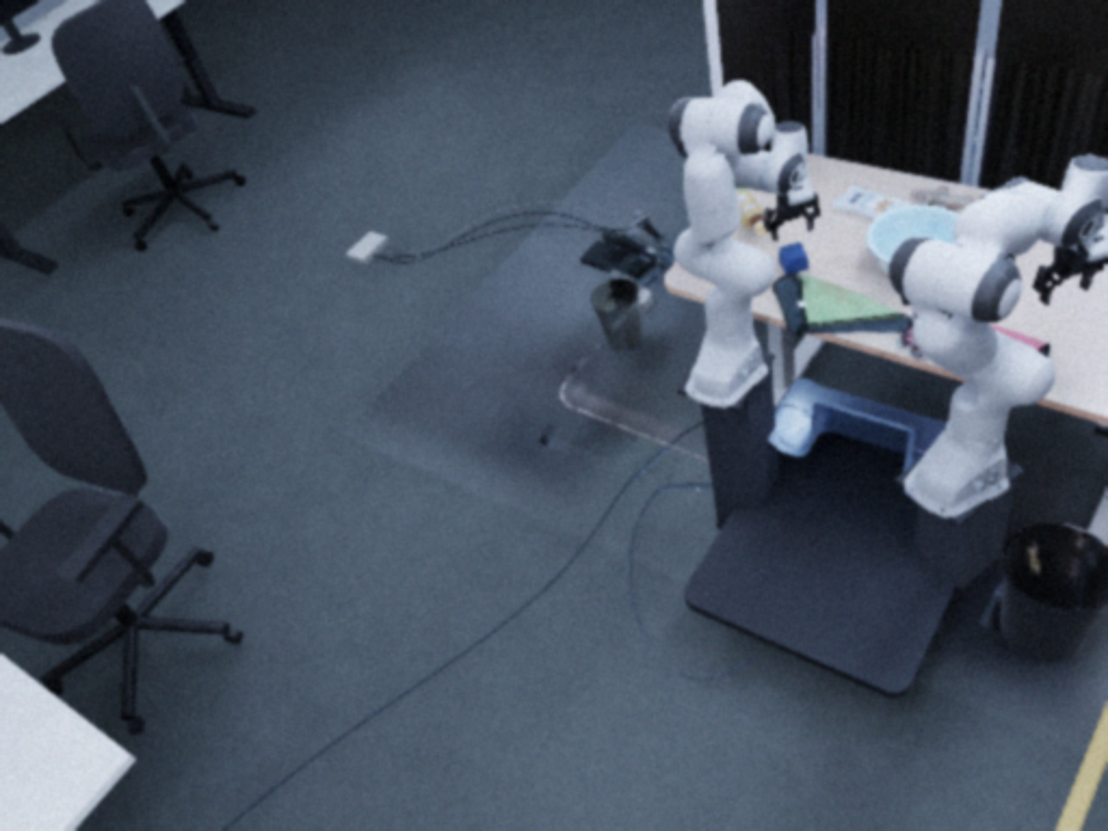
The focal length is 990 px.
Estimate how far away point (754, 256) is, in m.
2.198
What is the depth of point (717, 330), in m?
2.381
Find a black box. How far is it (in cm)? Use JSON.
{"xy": [622, 258], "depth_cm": 395.4}
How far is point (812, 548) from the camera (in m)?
2.701
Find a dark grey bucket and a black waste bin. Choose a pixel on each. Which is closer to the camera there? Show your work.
Dark grey bucket: at (615, 299), depth ≈ 362.2 cm
Black waste bin: at (1054, 581), depth ≈ 259.4 cm
Comparison: 259.4 < 362.2
Closer to the camera: black waste bin
